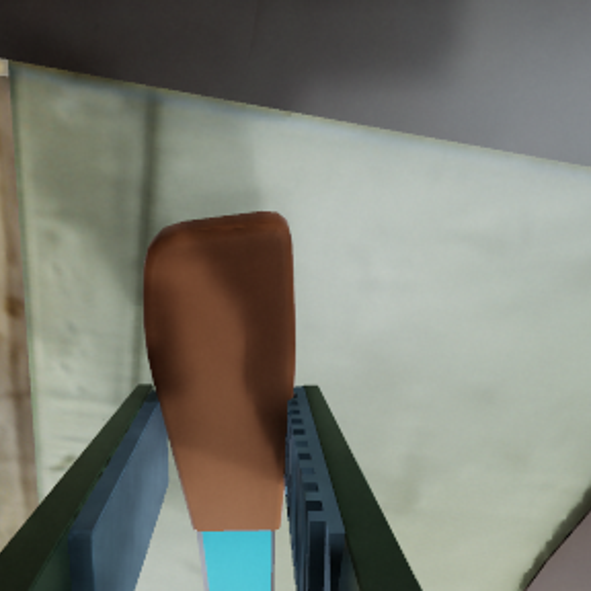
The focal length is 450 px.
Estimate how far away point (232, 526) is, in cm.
11.1
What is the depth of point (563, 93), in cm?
10.9
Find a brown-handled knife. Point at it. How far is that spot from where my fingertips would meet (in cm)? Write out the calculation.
Where the fingertips would meet: pixel (228, 437), depth ≈ 10.0 cm
Brown-handled knife: pixel (222, 282), depth ≈ 7.8 cm
Forward = object depth − fingertip depth = 7.8 − 10.0 = -2.2 cm
Right of the fingertips ≈ 0.0 cm
Down from the fingertips ≈ -3.4 cm
Distance = √(forward² + right² + down²) = √((-2.2)² + 0.0² + (-3.4)²) = 4.0 cm
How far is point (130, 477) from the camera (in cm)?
7.0
